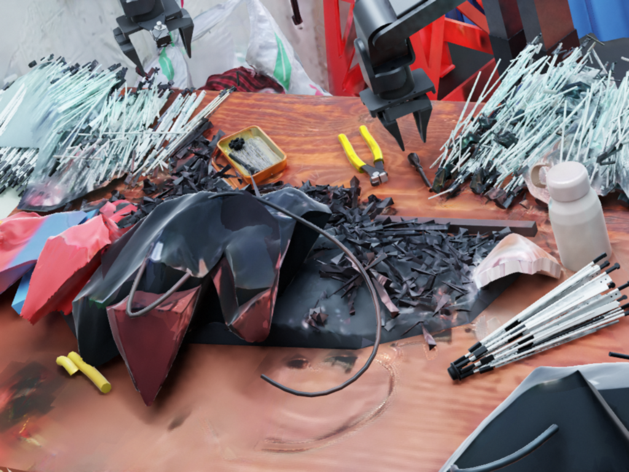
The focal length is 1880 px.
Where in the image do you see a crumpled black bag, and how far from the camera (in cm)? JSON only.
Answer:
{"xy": [199, 263], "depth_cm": 257.9}

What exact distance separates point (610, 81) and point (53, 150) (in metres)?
0.943

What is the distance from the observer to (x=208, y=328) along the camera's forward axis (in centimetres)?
263.0

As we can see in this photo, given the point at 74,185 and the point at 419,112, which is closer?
the point at 419,112

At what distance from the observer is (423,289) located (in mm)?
2568

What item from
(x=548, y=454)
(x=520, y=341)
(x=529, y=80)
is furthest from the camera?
(x=529, y=80)

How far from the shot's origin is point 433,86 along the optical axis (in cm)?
274.2

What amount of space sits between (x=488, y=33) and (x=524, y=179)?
1.515m

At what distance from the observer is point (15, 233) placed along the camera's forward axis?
2.872m

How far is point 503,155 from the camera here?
2750 mm

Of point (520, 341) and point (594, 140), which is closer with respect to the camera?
point (520, 341)

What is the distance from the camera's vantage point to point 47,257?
2.703 metres

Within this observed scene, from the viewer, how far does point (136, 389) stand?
101.43 inches

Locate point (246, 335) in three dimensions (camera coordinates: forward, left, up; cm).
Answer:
(247.2, 8.9, -13.1)

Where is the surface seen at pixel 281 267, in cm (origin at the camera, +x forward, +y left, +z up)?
(259.3, 4.6, -4.3)

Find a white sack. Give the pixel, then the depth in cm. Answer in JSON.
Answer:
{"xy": [265, 53], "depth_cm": 365.4}

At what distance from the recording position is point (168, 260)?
255.9cm

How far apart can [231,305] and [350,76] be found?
1.841 metres

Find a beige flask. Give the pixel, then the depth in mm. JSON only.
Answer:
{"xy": [585, 208], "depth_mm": 2478}

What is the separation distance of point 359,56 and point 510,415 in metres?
0.701
